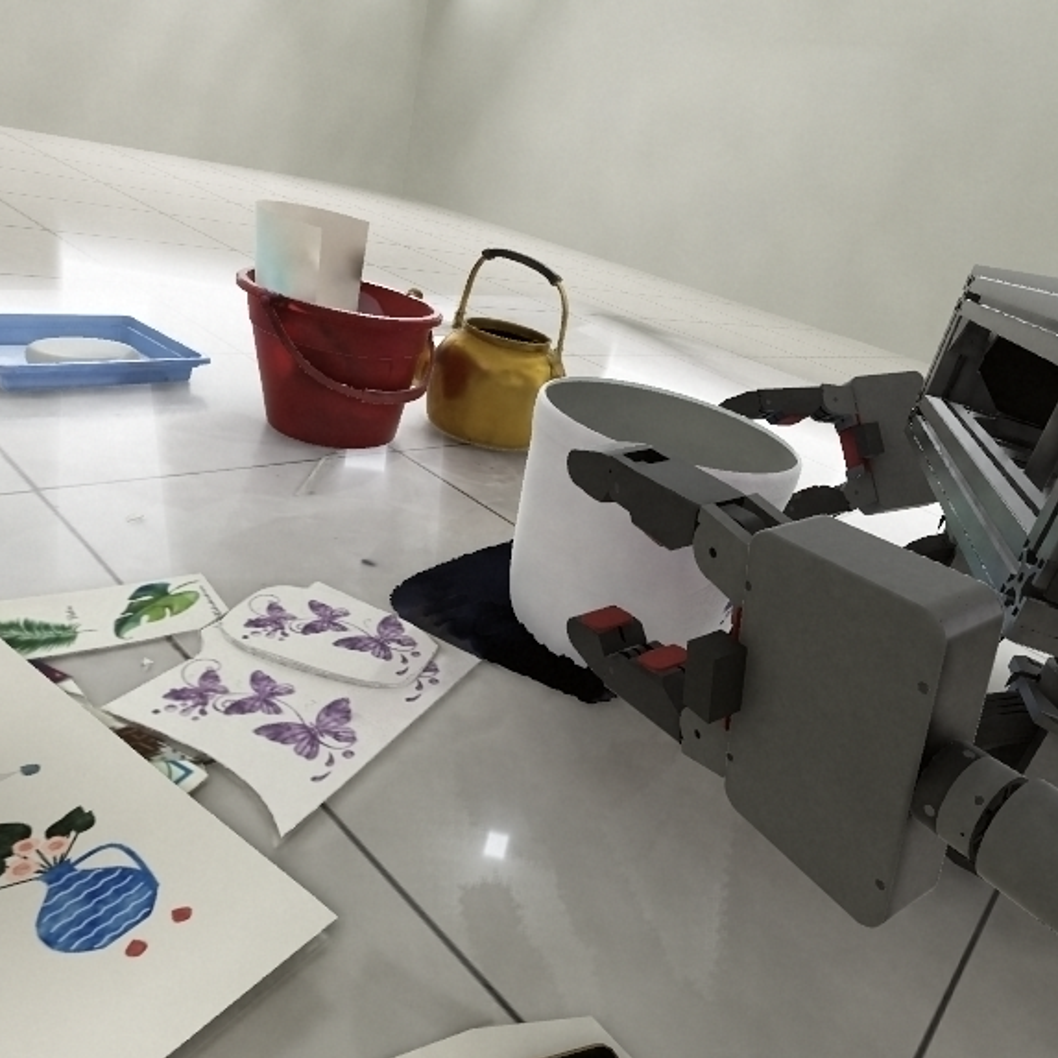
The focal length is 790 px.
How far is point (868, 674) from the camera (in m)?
0.347
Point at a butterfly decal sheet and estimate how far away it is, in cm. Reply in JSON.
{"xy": [257, 695], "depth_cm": 56.3}
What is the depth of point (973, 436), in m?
0.701
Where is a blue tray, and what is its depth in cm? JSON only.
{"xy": [0, 360], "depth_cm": 98.5}
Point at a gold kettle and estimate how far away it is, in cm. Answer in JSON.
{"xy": [495, 377], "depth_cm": 109.7}
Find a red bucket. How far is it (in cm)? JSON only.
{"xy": [333, 394], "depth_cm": 96.3}
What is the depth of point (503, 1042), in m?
0.387
